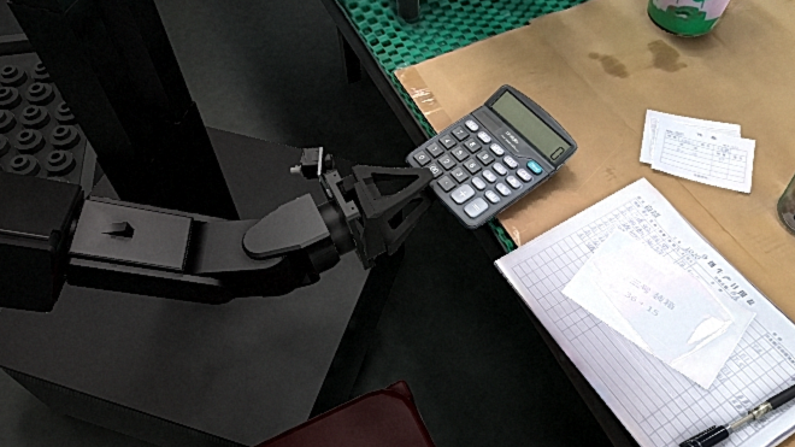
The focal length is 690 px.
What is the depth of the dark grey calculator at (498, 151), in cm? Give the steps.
Physical size ~ 15.2 cm
Opposite edges: (436, 197), (550, 114)
Size in the image = sqrt((550 - 436)**2 + (197 - 114)**2) = 141 px
Distance from the camera = focal length * physical size / size in the image = 690 * 15.2 / 141 = 74.4 cm
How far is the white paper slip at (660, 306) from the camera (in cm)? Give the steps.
Physical size ~ 14.9 cm
Opposite edges: (587, 259), (731, 351)
Size in the image = sqrt((731 - 587)**2 + (351 - 259)**2) = 171 px
Distance from the camera = focal length * physical size / size in the image = 690 * 14.9 / 171 = 60.1 cm
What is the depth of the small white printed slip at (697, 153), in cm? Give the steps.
Physical size ~ 10.4 cm
Opposite edges: (655, 143), (752, 167)
Size in the image = sqrt((752 - 655)**2 + (167 - 143)**2) = 100 px
Distance from the camera = focal length * physical size / size in the image = 690 * 10.4 / 100 = 71.8 cm
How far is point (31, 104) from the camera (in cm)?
172.3
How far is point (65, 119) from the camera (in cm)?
167.3
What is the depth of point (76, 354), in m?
1.184
